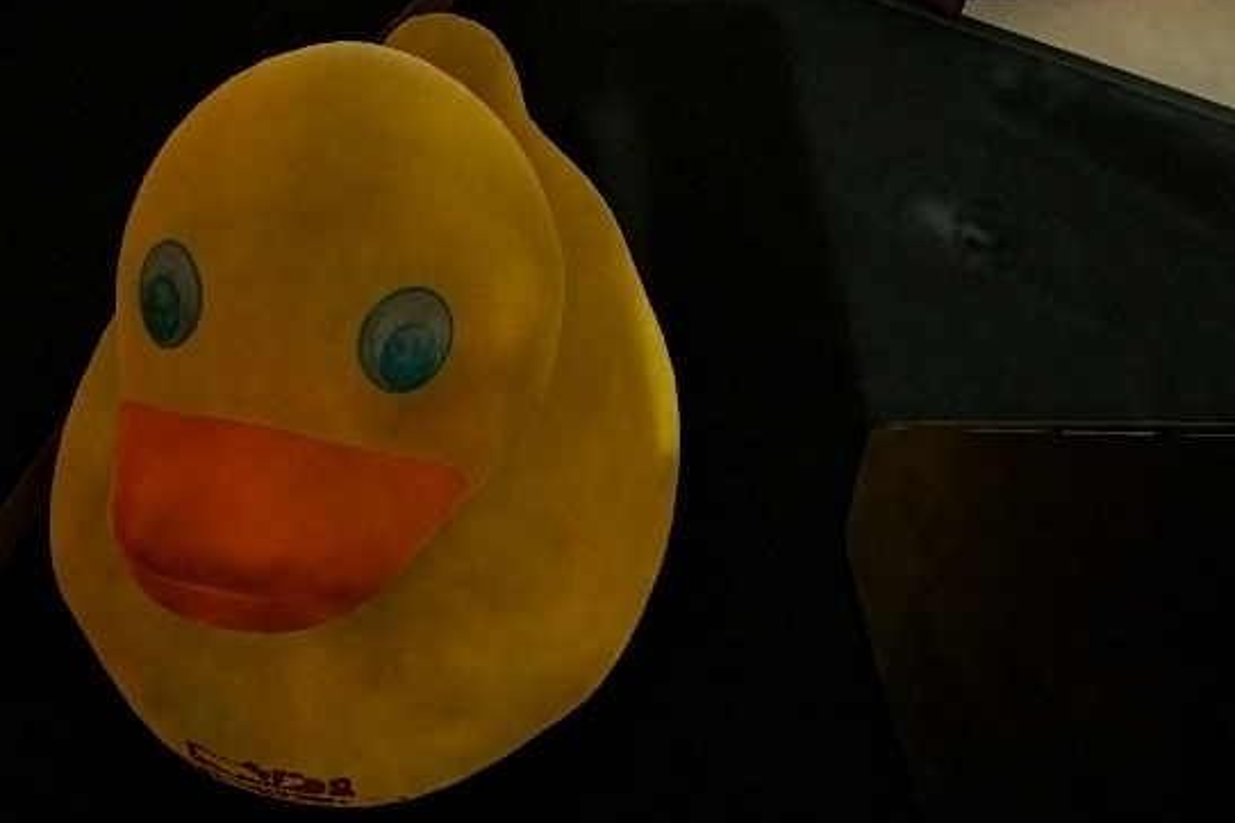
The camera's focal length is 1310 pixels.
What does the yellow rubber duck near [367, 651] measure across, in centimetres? Best guess: 6.5 cm.
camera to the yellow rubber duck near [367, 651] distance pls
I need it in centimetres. Approximately 10.9 cm.
